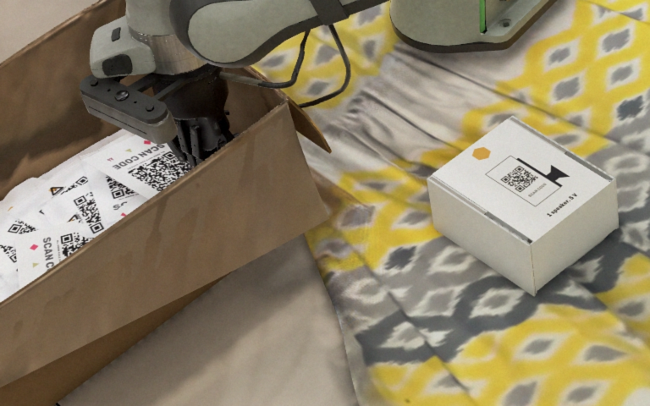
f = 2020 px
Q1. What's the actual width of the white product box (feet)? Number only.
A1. 0.6

